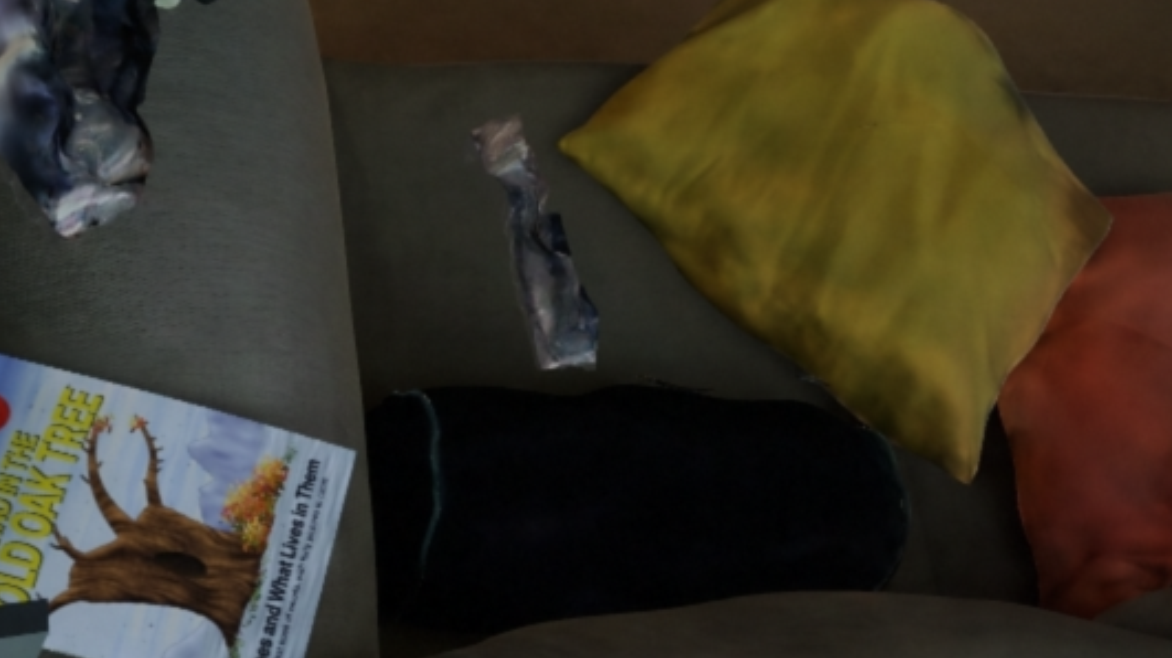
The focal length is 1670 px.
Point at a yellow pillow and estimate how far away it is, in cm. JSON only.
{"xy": [870, 210], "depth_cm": 137.8}
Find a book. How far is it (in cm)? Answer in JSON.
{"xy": [14, 515], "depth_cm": 85.6}
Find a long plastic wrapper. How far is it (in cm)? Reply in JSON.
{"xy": [552, 308], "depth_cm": 132.1}
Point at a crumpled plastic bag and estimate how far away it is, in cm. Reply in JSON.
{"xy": [60, 56], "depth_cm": 93.0}
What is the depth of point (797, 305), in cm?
136.7
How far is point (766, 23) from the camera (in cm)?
146.3
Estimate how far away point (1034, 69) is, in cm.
242.3
